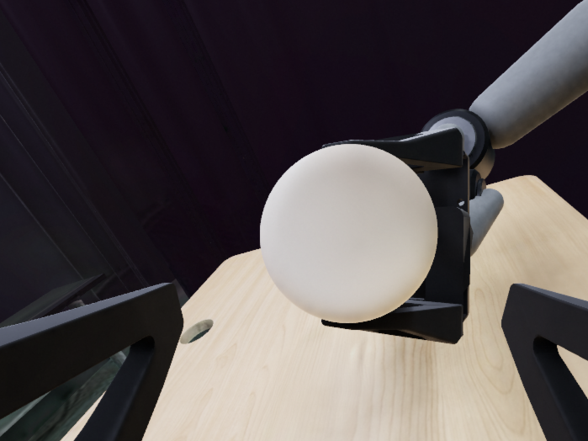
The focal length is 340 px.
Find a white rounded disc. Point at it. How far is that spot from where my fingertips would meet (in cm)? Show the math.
Where the fingertips would meet: at (342, 305), depth ≈ 9.3 cm
White rounded disc: at (359, 215), depth ≈ 11.6 cm
Ahead = object depth - fingertip depth = 11.6 - 9.3 = 2.3 cm
Right of the fingertips ≈ 0.6 cm
Down from the fingertips ≈ -2.6 cm
Total distance = √(ahead² + right² + down²) = √(2.3² + 0.6² + (-2.6)²) = 3.5 cm
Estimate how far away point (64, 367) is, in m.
0.055
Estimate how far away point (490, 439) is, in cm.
21.4
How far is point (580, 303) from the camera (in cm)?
6.8
